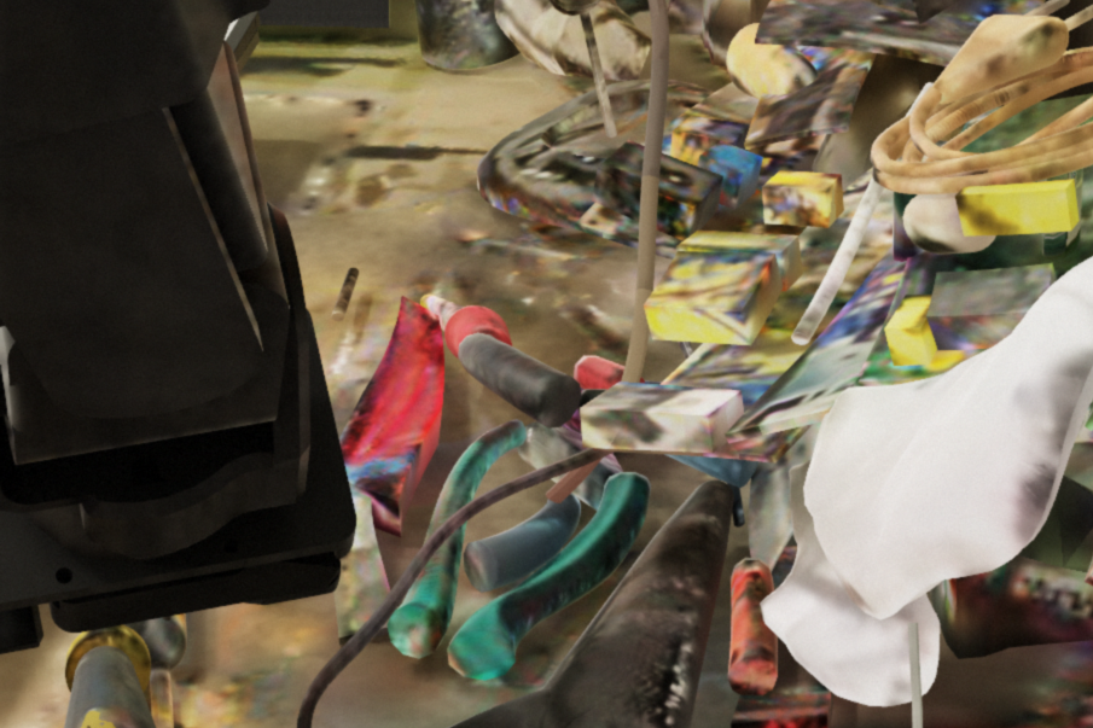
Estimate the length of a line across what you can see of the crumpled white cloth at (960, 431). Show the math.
Real span ≈ 12.6 cm
Endpoints: (800, 663), (1075, 266)
Span in the image = √((1075 − 800)² + (663 − 266)²) = 483 px
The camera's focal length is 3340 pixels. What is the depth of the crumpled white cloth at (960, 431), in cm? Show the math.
Depth = focal length × real span / span in the image = 3340 × 12.6 / 483 = 87.1 cm
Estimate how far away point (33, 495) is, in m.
0.74
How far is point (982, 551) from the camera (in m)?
0.79
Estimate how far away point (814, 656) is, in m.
0.85
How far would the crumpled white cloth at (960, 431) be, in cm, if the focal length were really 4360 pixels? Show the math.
Depth = focal length × real span / span in the image = 4360 × 12.6 / 483 = 113.7 cm
